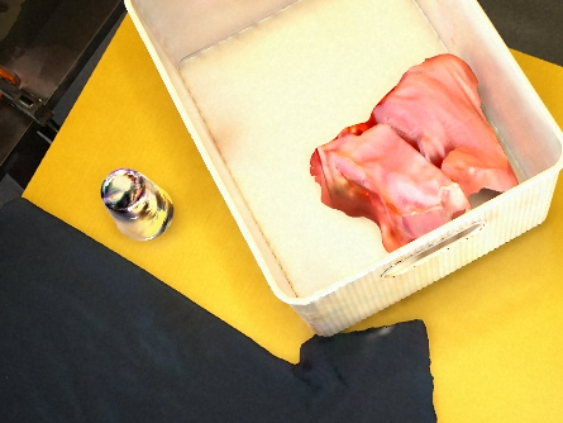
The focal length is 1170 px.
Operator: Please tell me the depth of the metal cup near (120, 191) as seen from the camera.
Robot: about 1185 millimetres
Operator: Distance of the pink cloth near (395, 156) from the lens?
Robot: about 1136 millimetres
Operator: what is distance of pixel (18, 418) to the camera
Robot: about 1191 millimetres
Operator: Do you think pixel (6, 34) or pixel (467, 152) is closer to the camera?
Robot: pixel (467, 152)
